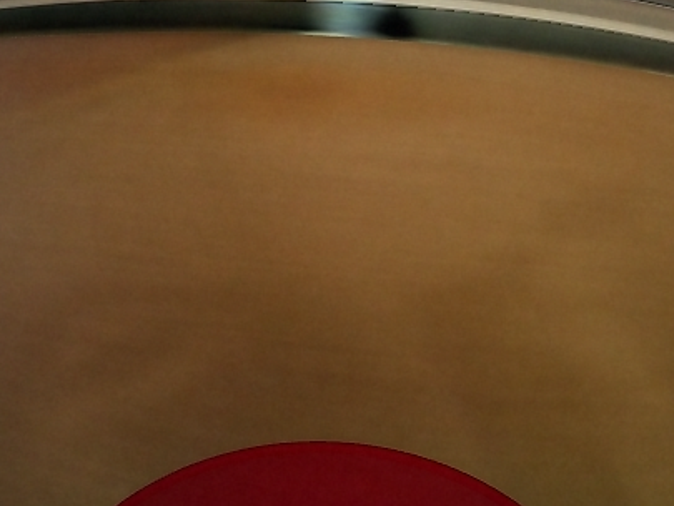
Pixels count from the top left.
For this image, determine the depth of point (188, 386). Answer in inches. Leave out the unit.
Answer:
10.7
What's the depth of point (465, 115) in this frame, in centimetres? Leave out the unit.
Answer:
39.4
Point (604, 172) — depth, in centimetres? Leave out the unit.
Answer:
36.0
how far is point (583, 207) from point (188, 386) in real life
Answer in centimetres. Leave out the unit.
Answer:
25.1
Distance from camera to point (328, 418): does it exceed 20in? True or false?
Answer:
false
